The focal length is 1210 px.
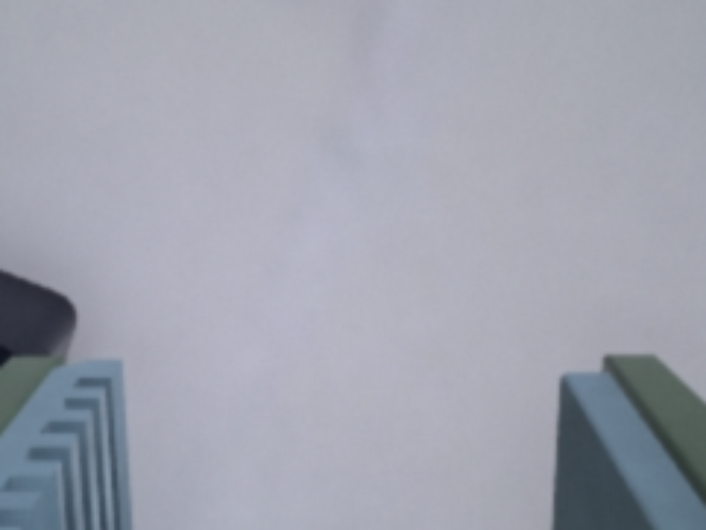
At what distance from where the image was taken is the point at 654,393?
0.232 feet

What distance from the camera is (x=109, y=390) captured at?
0.243ft

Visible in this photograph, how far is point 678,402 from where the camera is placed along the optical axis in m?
0.069

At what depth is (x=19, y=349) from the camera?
109 millimetres

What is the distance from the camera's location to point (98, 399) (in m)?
0.070

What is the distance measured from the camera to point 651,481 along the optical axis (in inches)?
2.33
